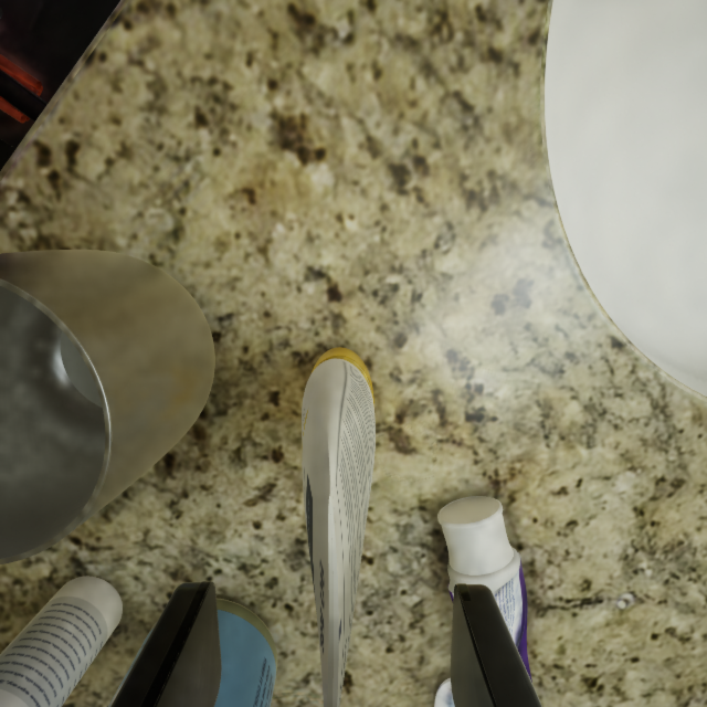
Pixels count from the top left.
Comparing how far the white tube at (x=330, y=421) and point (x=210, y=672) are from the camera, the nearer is point (x=210, y=672).
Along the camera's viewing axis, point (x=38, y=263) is 14.0 cm out.
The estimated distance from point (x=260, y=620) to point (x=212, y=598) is 18.7 cm.
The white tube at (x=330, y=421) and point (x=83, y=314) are 7.1 cm apart.
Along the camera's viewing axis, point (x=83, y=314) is 13.1 cm out.
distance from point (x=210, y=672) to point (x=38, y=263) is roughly 11.3 cm
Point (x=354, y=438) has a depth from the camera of 13.0 cm.
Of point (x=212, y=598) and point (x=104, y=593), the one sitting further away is point (x=104, y=593).
